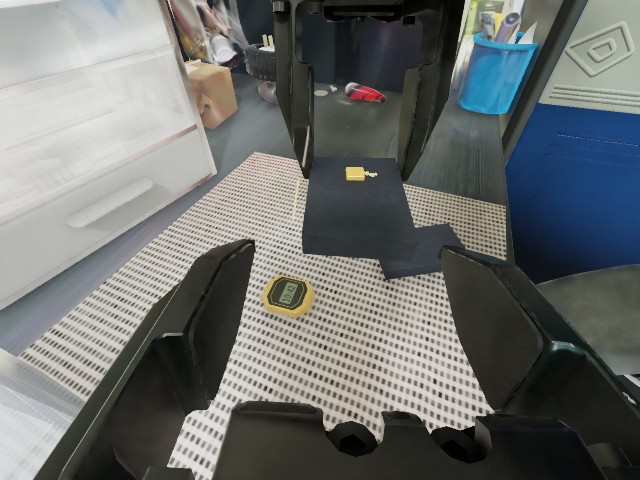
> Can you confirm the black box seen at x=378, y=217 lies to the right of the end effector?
yes
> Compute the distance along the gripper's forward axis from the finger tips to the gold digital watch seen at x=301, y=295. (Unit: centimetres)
7.8
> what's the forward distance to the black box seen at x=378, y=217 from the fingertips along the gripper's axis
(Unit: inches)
0.8
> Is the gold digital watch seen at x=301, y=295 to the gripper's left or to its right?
left
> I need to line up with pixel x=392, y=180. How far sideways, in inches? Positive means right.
+0.9
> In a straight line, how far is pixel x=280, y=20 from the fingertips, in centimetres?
9.7
